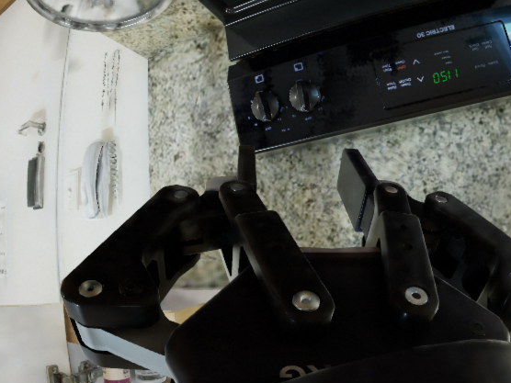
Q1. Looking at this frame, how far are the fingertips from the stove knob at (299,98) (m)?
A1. About 0.418 m.

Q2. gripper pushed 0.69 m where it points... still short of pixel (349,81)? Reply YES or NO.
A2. NO.

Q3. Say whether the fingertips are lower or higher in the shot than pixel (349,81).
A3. Lower.

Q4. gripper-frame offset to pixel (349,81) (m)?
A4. 0.145 m right, 0.046 m down and 0.413 m forward.

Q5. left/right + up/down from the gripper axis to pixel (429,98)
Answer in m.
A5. 0.262 m right and 0.051 m down.

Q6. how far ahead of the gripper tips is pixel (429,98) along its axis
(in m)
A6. About 0.352 m.

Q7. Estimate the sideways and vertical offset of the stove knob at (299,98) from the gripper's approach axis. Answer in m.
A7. 0.063 m right and 0.077 m down.

